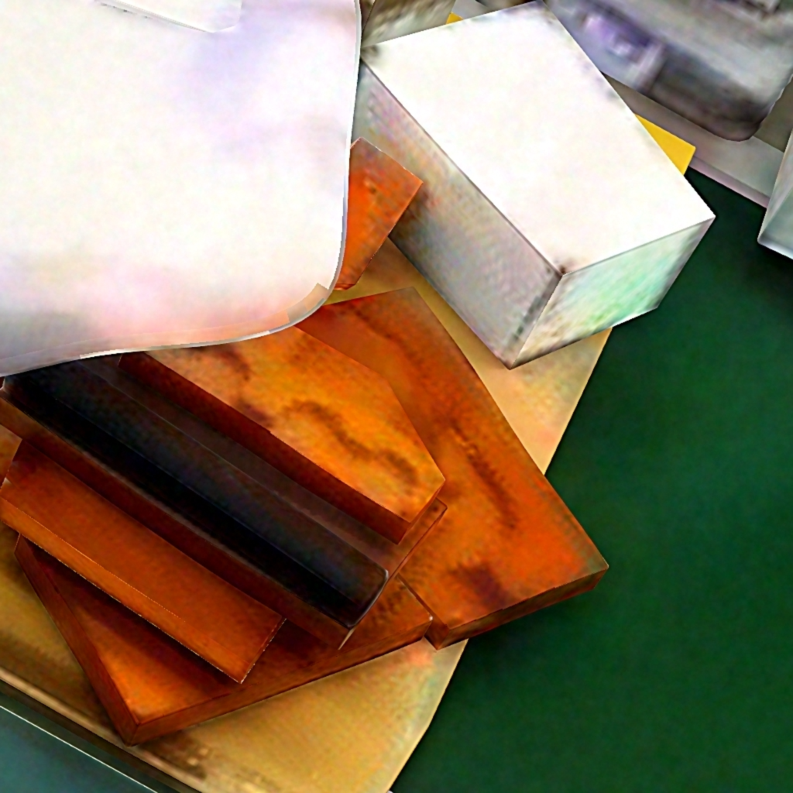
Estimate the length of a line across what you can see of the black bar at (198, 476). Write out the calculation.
Actual size ~ 2.1 cm
Opposite edges: (177, 507), (214, 453)
Size in the image = sqrt((214 - 177)**2 + (507 - 453)**2) = 65 px
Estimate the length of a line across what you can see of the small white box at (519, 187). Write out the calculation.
Actual size ~ 15.0 cm
Opposite edges: (400, 37), (626, 320)
Size in the image = sqrt((626 - 400)**2 + (320 - 37)**2) = 362 px
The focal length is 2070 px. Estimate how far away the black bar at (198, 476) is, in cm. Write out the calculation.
Distance from the camera = focal length * actual size / size in the image = 2070 * 2.1 / 65 = 66.9 cm
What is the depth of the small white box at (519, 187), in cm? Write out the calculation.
Distance from the camera = focal length * actual size / size in the image = 2070 * 15.0 / 362 = 85.8 cm
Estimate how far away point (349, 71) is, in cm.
78.1
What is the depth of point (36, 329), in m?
0.653
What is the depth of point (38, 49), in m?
0.741
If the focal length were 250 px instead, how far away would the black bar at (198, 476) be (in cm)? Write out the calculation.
Distance from the camera = focal length * actual size / size in the image = 250 * 2.1 / 65 = 8.1 cm
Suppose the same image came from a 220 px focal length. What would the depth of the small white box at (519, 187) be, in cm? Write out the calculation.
Distance from the camera = focal length * actual size / size in the image = 220 * 15.0 / 362 = 9.1 cm
